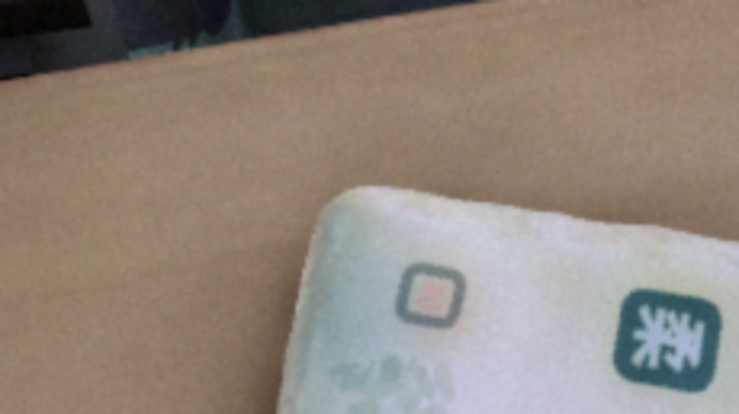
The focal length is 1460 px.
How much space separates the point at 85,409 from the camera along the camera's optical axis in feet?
1.026

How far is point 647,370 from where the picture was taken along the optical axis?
0.903ft

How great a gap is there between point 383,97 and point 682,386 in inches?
4.04

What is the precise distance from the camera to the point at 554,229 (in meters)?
0.286

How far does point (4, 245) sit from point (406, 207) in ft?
0.319

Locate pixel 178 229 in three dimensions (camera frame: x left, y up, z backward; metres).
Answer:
(0.043, -0.005, -0.327)

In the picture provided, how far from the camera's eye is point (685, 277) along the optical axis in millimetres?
282

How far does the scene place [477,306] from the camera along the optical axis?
0.279 meters

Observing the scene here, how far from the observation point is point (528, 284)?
0.280 m

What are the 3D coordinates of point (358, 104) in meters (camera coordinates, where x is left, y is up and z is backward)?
(0.003, 0.024, -0.338)

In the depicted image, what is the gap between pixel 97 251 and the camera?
324 mm

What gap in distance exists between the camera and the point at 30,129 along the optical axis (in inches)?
13.12

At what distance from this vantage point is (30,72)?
340 mm

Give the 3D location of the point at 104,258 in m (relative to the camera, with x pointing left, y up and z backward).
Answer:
(0.059, -0.011, -0.324)
